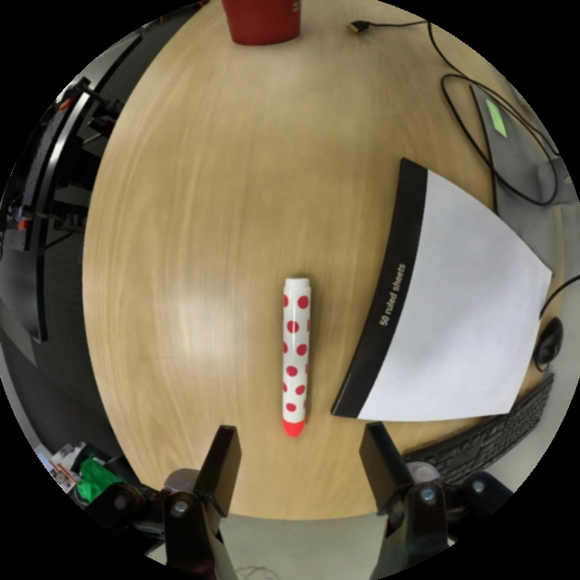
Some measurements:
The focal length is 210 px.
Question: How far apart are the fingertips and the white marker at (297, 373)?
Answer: Around 5.1 cm

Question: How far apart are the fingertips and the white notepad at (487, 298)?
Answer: Around 19.5 cm

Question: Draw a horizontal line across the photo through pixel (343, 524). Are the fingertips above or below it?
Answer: Above

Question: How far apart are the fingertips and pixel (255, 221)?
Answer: Around 13.0 cm

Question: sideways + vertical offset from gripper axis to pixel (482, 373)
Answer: Right by 19.8 cm, down by 2.9 cm

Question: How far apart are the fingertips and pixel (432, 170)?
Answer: Around 21.3 cm

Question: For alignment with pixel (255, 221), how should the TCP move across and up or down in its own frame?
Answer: Left by 2.9 cm, up by 10.6 cm

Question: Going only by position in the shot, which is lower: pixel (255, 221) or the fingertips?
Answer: The fingertips

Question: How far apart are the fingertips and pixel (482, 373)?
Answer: Around 20.9 cm

